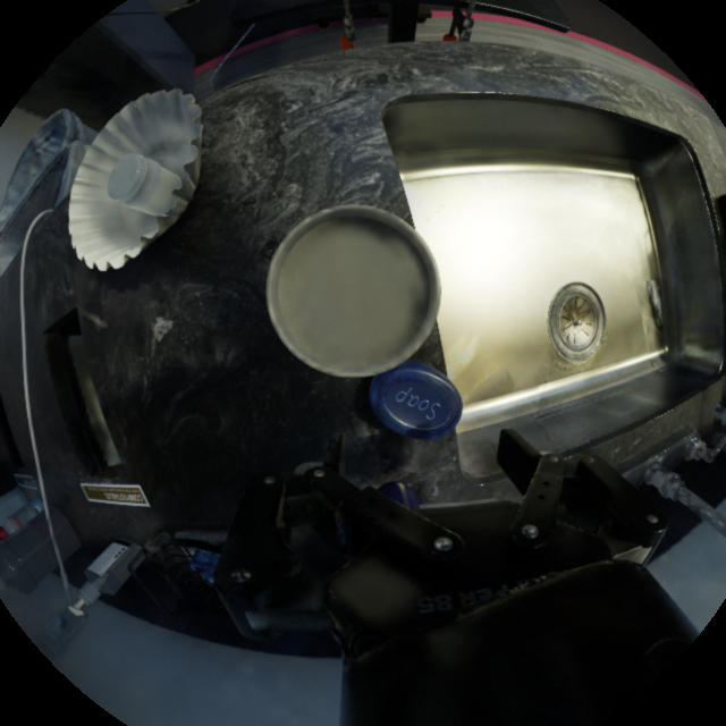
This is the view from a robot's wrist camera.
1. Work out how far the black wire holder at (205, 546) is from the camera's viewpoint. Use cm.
It's about 23.6 centimetres away.
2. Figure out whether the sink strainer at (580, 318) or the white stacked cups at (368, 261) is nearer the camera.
The white stacked cups is nearer.
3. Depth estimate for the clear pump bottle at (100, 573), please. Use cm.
Depth: 22.6 centimetres.
